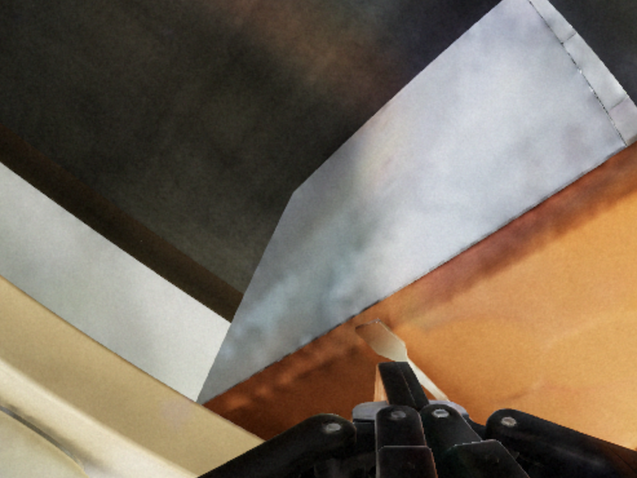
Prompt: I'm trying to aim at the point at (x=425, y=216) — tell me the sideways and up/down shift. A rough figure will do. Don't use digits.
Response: right: six centimetres / up: four centimetres

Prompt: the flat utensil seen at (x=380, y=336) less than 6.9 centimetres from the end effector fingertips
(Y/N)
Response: N

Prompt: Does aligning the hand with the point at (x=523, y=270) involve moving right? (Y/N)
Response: Y

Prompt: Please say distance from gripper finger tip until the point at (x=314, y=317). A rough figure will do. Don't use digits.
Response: twenty-seven centimetres

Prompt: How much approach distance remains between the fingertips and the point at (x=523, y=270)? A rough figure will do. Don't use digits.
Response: nine centimetres

